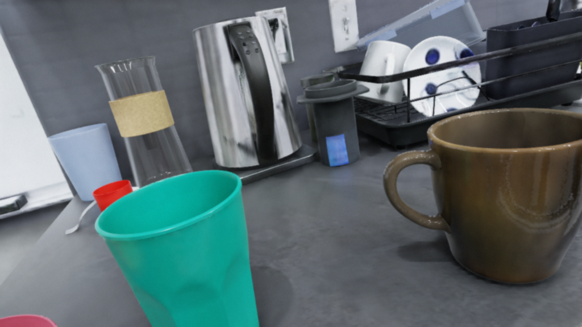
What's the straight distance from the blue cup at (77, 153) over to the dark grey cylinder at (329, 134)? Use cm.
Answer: 40.9
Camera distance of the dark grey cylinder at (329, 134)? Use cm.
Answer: 48.9
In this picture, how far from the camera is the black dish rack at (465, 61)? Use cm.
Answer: 46.8
